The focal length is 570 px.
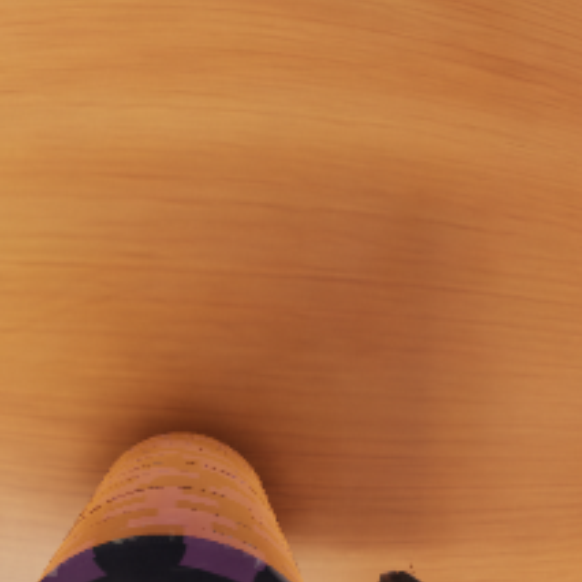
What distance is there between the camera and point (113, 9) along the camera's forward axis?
0.130 m

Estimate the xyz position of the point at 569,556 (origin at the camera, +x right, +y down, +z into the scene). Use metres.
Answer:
(0.081, 0.071, 0.138)

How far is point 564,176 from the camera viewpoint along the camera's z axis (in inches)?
5.70

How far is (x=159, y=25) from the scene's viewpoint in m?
0.131

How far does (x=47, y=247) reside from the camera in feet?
0.403

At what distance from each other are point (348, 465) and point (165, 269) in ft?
0.204

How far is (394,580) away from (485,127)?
0.366ft

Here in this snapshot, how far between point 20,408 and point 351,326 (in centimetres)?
7.9

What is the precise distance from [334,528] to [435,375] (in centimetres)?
4.4

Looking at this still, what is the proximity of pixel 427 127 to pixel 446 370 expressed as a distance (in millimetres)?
60

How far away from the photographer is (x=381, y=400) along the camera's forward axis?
0.132 metres

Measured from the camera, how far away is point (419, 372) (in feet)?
0.439

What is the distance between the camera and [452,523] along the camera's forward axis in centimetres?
13.3

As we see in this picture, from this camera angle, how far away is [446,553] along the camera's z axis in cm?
13.2

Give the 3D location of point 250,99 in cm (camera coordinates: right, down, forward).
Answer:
(-0.9, -4.6, 13.3)

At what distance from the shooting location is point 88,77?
0.418ft

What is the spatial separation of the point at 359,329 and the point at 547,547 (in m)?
0.082

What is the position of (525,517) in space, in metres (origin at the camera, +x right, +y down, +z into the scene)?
(0.064, 0.058, 0.136)
